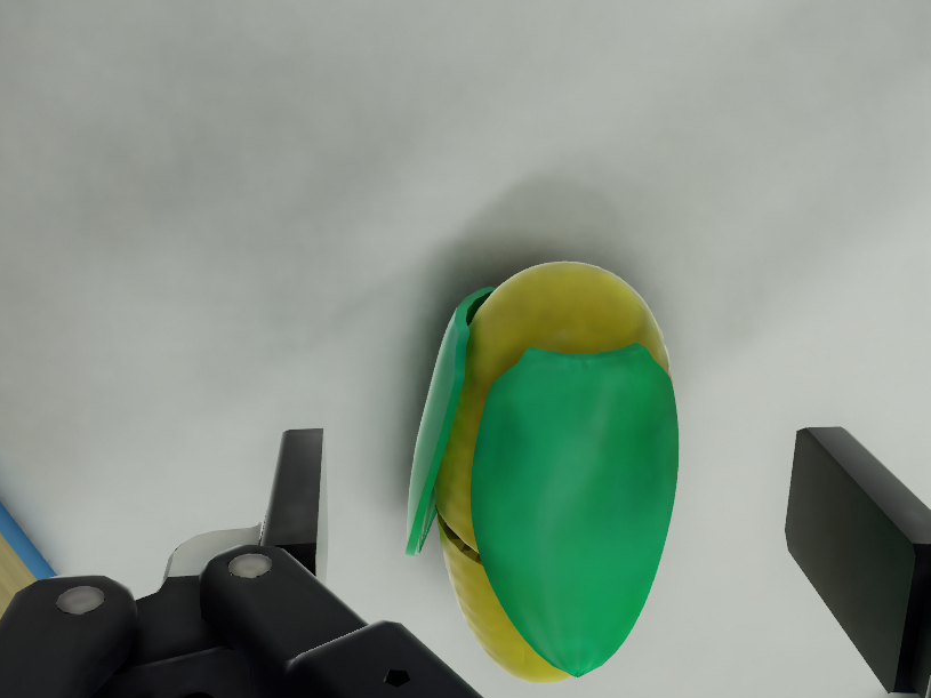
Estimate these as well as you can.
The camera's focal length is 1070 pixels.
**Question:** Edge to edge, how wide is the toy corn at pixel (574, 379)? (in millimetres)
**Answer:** 42 millimetres.

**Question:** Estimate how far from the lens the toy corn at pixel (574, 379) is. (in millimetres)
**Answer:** 156 millimetres.

